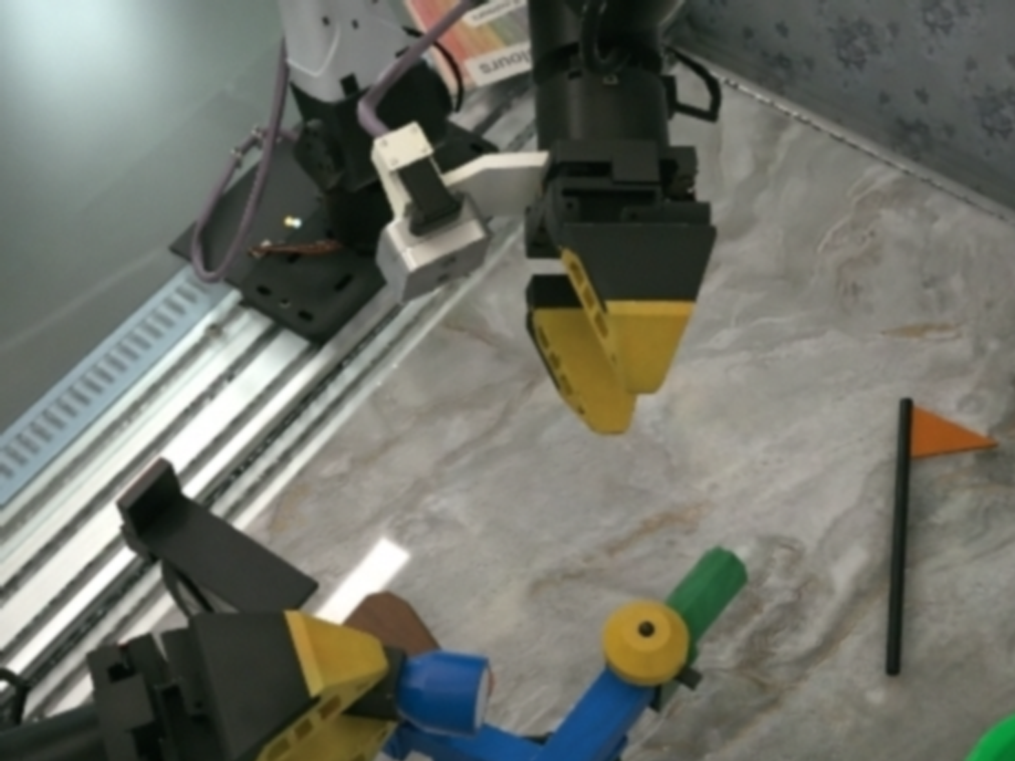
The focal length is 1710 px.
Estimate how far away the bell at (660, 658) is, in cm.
70.6
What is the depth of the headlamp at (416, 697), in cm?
62.0
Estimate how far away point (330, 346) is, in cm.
110.1
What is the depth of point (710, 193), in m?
1.171
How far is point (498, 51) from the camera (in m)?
1.228
